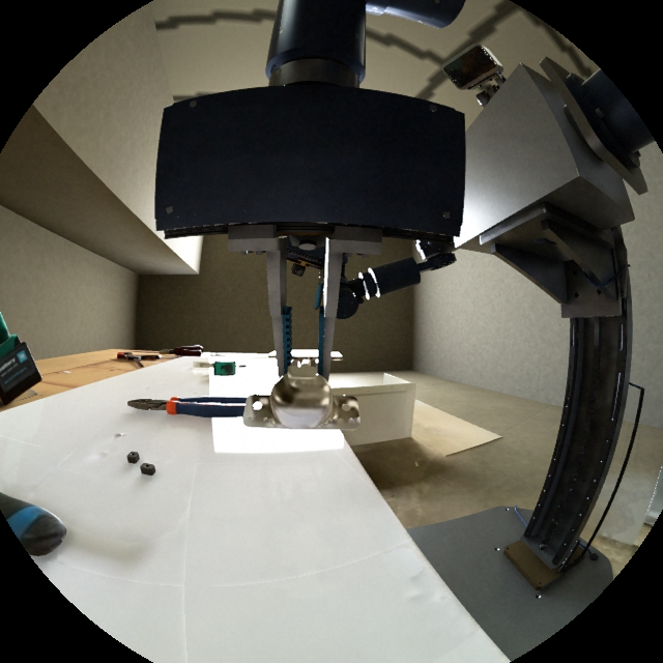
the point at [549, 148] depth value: 16.4 centimetres
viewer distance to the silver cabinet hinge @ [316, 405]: 12.8 centimetres
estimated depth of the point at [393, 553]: 10.6 centimetres
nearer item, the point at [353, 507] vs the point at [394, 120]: the point at [394, 120]
